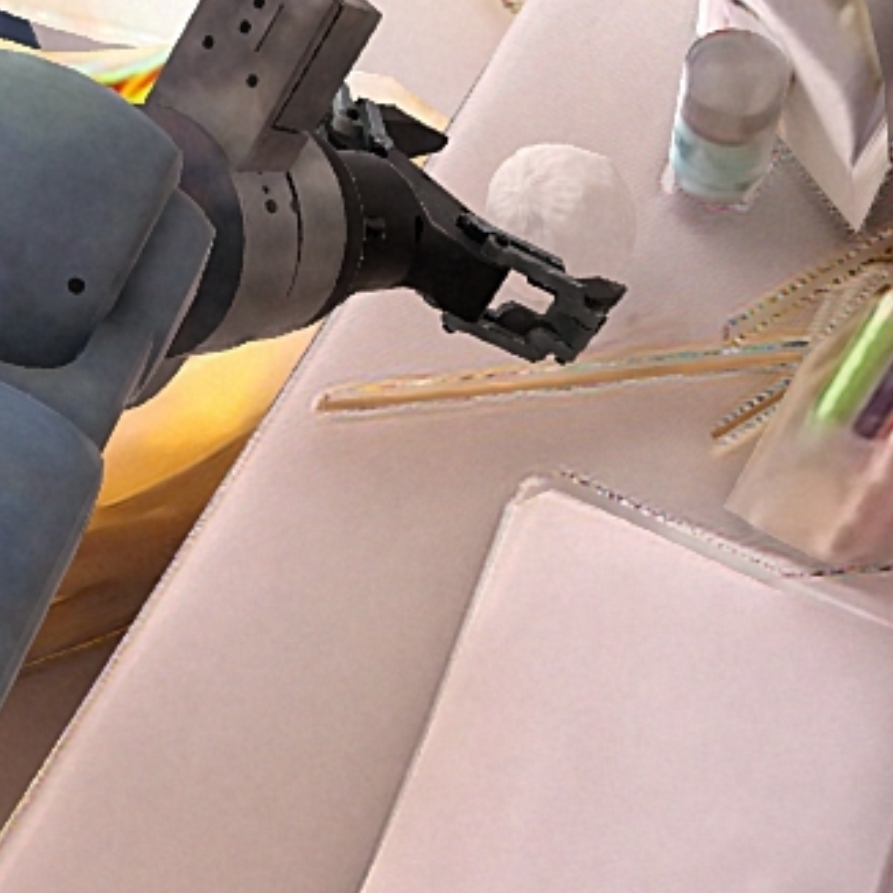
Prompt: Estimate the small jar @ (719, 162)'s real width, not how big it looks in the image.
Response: 47 millimeters

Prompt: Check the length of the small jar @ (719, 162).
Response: 80 millimeters

